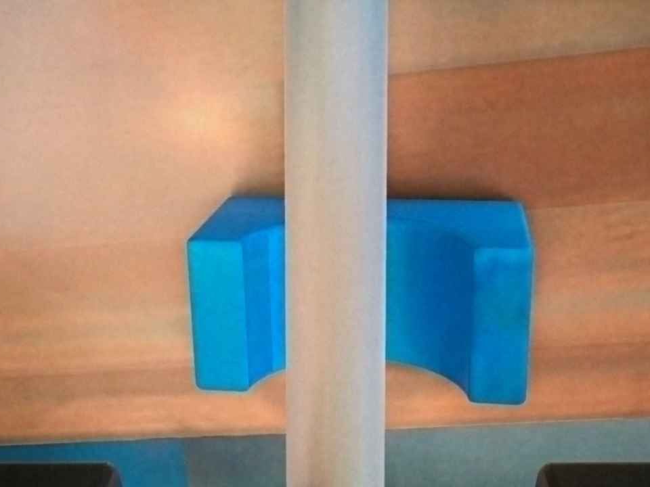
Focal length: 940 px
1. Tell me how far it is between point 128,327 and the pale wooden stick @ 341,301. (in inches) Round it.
Straight line: 4 in.
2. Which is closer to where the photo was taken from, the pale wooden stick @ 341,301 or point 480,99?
The nearer one is the pale wooden stick @ 341,301.
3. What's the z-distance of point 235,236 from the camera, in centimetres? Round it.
I'd estimate 17 cm.
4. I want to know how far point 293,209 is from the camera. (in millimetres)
Somewhere near 136 mm.
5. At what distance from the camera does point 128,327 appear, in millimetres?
It's roughly 214 mm from the lens.
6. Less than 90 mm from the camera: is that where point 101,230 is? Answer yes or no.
no
